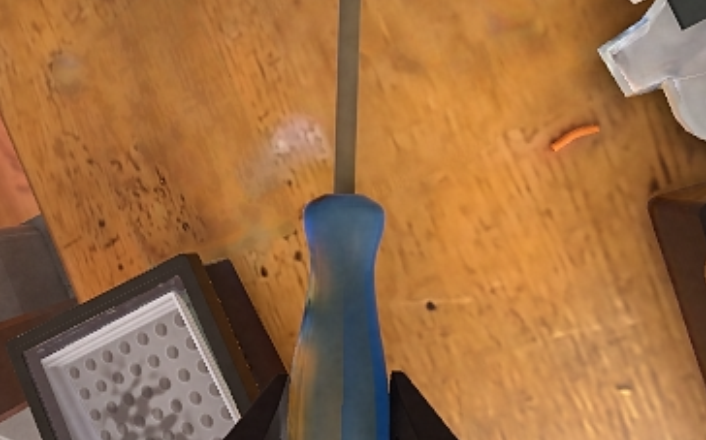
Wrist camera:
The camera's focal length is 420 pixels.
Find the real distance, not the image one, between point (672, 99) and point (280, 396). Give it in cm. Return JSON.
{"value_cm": 16.6}

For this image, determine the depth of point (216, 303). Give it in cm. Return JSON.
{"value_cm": 15.6}

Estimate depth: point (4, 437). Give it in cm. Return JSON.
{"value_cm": 62.6}

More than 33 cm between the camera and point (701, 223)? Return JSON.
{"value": false}

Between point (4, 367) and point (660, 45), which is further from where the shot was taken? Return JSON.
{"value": "point (4, 367)"}

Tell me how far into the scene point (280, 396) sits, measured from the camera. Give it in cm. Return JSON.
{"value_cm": 9.2}

